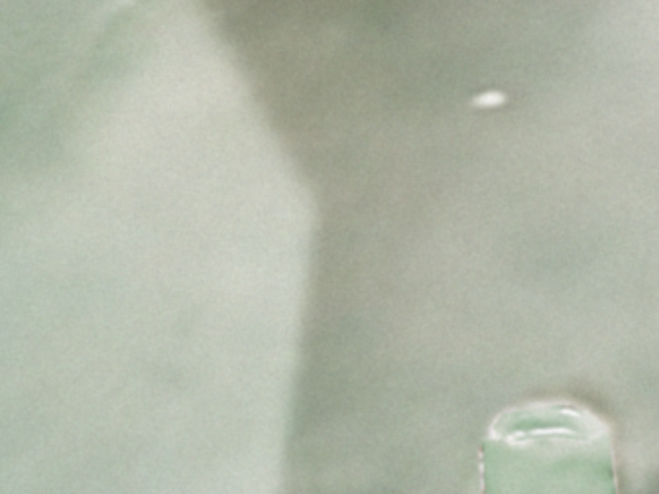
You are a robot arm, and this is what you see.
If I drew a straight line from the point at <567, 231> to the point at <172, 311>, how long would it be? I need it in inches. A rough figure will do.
Approx. 3 inches
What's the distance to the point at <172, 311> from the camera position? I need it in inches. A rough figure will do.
Approx. 7 inches
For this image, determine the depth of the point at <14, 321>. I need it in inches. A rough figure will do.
Approx. 8 inches
